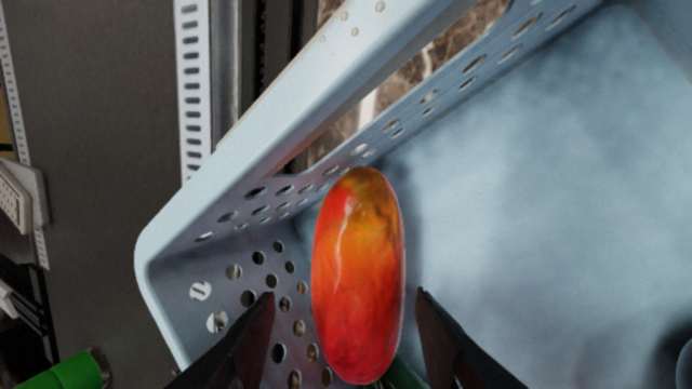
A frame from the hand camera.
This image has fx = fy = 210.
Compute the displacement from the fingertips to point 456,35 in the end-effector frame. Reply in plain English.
58 millimetres to the right, 109 millimetres up and 65 millimetres forward in the gripper frame.
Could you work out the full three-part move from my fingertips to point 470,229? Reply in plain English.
Approximately 68 millimetres to the right, 19 millimetres up and 27 millimetres forward.
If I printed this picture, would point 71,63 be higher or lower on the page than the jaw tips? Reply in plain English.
In the picture, point 71,63 appears higher than the jaw tips.
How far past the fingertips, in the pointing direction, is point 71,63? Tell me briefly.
210 millimetres ahead.
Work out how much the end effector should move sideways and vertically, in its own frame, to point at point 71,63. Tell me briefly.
Go 298 millimetres to the left and 112 millimetres up.
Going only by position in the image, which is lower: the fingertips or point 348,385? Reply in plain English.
Point 348,385 is lower in the image.
